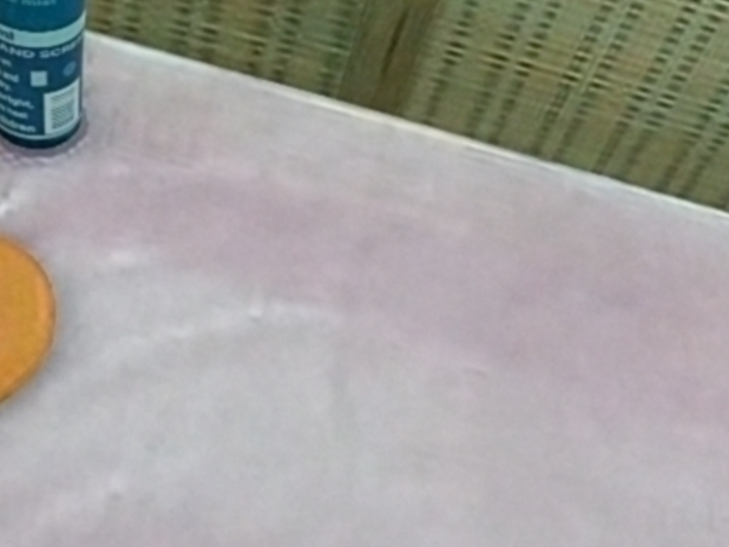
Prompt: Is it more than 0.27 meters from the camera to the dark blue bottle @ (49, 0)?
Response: Yep.

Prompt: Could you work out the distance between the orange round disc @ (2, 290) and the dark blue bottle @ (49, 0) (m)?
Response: Best guess: 0.118 meters.

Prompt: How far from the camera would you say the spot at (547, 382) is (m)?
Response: Maybe 0.506 meters.

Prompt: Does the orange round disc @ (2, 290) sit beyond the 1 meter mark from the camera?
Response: Nope.

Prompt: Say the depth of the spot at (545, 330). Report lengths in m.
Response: Its depth is about 0.523 meters.

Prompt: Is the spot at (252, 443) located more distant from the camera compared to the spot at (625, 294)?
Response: Nope.

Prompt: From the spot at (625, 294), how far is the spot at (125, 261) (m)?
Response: Estimated: 0.243 meters.

